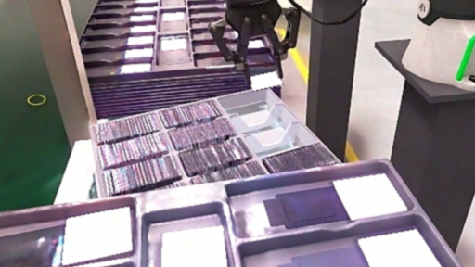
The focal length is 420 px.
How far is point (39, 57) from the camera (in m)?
1.001
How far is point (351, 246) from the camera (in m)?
0.317
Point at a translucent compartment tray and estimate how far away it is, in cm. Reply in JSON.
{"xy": [256, 130], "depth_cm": 69.2}
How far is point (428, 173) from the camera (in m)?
0.822
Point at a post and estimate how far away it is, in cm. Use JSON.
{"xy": [77, 98], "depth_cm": 64.1}
